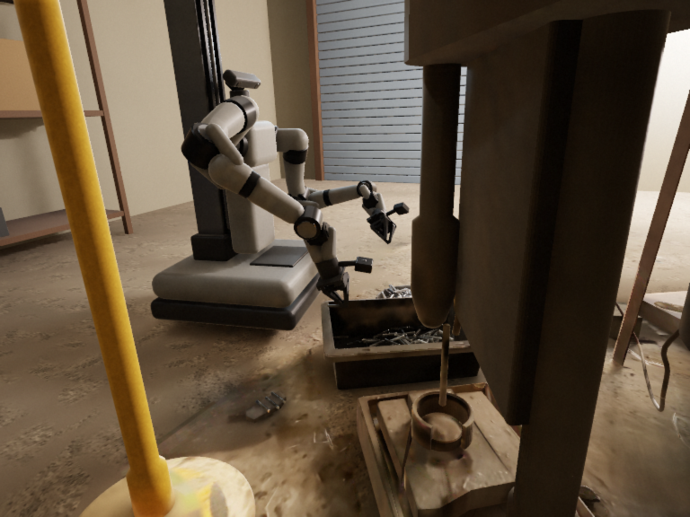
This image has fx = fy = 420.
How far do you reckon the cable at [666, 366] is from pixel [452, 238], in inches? Somewhere around 13.9 inches.
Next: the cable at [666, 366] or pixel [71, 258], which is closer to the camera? Closer: the cable at [666, 366]
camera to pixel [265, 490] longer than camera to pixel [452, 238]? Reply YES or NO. YES
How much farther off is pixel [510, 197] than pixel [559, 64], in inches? My estimate is 3.7 inches.
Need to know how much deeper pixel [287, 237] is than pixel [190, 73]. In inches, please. Something like 46.4 inches.
